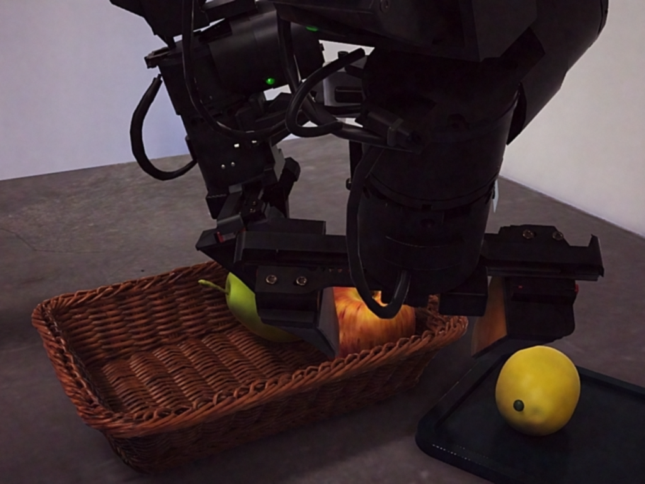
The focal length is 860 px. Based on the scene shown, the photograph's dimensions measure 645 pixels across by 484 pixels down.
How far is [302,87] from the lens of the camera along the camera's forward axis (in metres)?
0.284

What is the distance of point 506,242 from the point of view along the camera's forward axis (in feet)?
1.313

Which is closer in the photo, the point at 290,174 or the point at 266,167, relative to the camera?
the point at 266,167

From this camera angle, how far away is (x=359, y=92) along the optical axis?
0.406 meters

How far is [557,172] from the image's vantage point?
1060 mm

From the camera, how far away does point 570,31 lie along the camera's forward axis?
33.0 centimetres

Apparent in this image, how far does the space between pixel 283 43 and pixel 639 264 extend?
66.0 centimetres

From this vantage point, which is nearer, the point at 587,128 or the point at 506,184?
the point at 587,128

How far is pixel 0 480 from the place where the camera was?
21.83 inches

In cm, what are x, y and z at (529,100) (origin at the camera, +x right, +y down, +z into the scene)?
(7.6, -5.2, 31.4)

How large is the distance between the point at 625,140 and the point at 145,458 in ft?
2.174

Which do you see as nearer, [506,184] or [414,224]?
[414,224]

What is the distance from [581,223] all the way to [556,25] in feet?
2.323

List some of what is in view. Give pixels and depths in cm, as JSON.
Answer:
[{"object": "yellow lemon", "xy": [542, 383], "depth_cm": 57.2}]

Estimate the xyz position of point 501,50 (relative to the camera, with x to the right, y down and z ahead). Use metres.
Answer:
(0.060, -0.064, 0.285)

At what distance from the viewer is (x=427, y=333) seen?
24.24 inches

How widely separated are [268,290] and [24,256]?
55.7cm

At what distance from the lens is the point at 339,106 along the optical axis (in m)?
0.419
